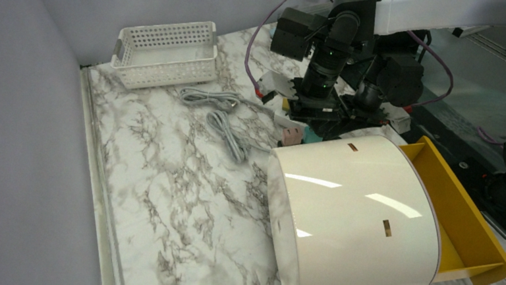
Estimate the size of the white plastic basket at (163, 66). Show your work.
True span ~ 29.5 cm
Opposite edges: (111, 59), (217, 51)
Span in pixels = sqrt((217 - 111)**2 + (59 - 51)**2) = 106 px
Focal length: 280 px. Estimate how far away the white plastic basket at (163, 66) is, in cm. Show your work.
Depth = focal length * true span / span in pixels = 280 * 29.5 / 106 = 77.9 cm
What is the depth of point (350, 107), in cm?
57.4
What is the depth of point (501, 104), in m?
0.785
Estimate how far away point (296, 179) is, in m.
0.349
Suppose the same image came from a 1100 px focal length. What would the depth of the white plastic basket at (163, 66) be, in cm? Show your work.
Depth = focal length * true span / span in pixels = 1100 * 29.5 / 106 = 306.1 cm
